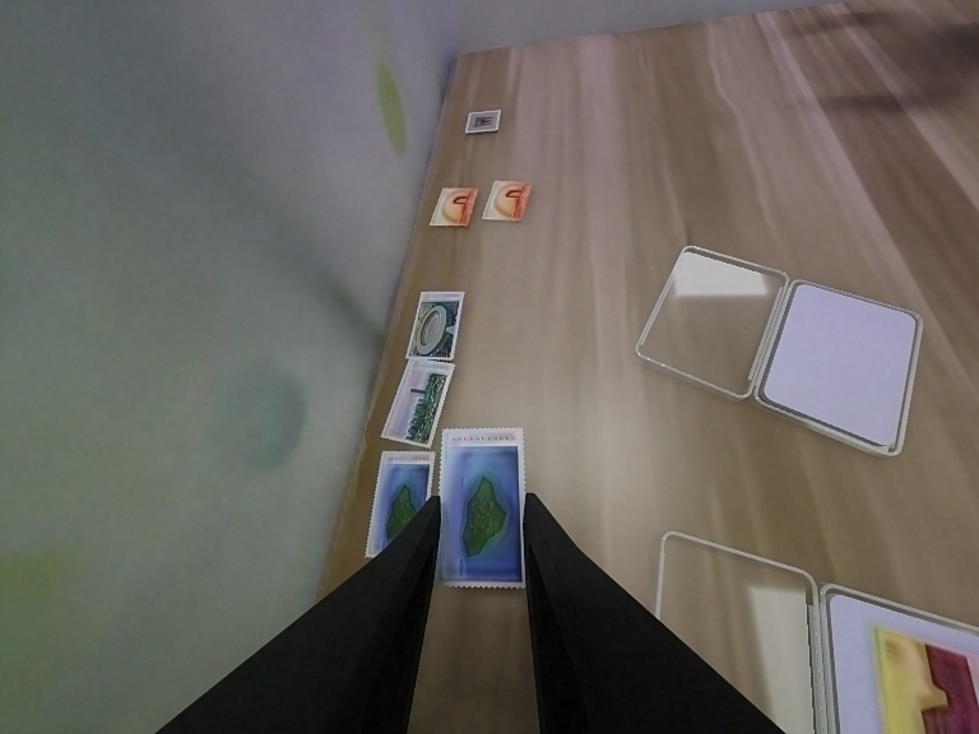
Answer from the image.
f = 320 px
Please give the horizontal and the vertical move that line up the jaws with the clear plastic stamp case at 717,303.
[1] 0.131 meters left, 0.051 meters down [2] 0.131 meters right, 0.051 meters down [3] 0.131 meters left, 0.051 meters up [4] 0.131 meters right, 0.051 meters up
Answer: 4
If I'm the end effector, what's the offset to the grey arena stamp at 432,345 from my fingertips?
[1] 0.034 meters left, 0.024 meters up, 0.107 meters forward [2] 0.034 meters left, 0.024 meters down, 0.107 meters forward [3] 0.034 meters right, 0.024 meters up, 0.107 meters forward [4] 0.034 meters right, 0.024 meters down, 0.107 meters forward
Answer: 1
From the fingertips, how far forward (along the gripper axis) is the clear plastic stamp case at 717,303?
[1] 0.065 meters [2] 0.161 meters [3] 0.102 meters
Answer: 3
